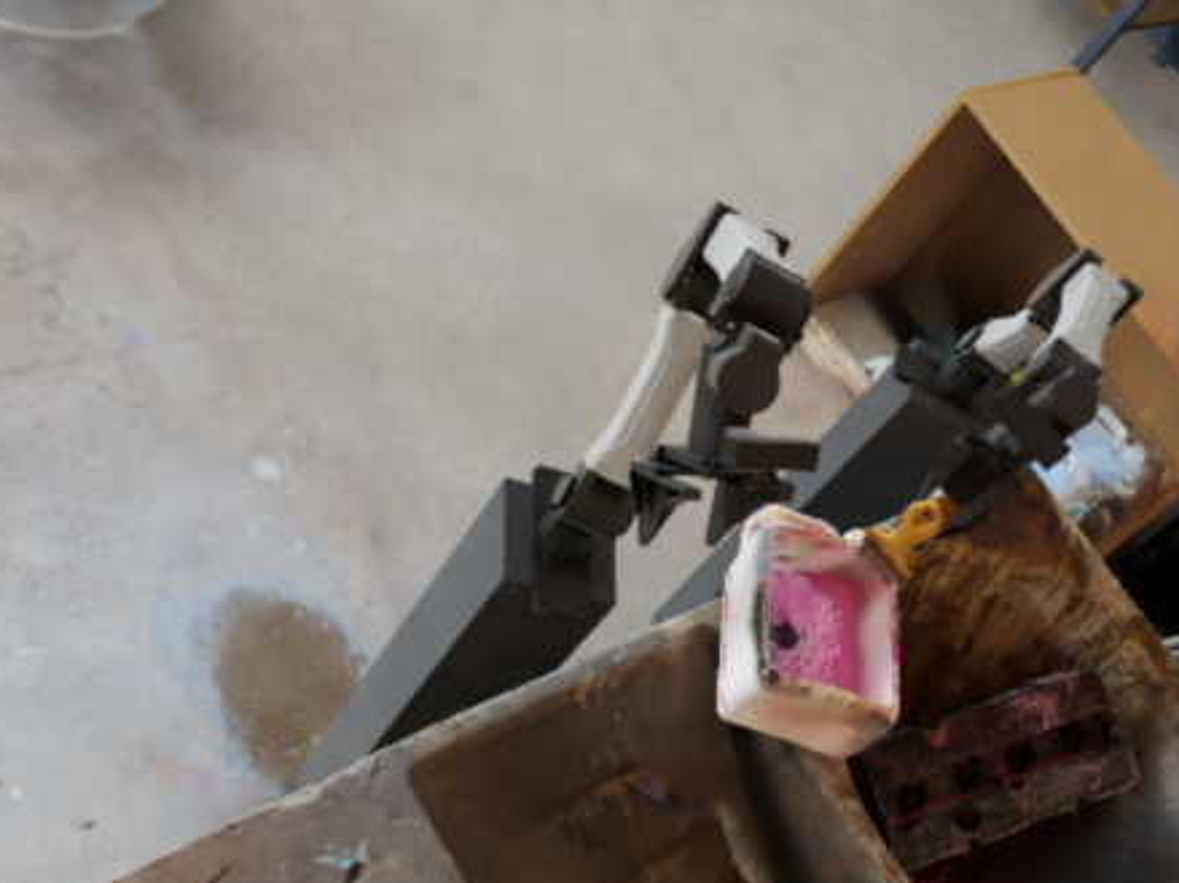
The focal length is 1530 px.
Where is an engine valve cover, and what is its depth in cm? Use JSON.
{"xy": [935, 836], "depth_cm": 200.1}
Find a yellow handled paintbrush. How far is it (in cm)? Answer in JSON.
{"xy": [874, 551], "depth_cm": 173.2}
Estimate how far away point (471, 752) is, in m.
1.59
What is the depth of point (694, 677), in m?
1.80
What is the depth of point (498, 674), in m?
1.89
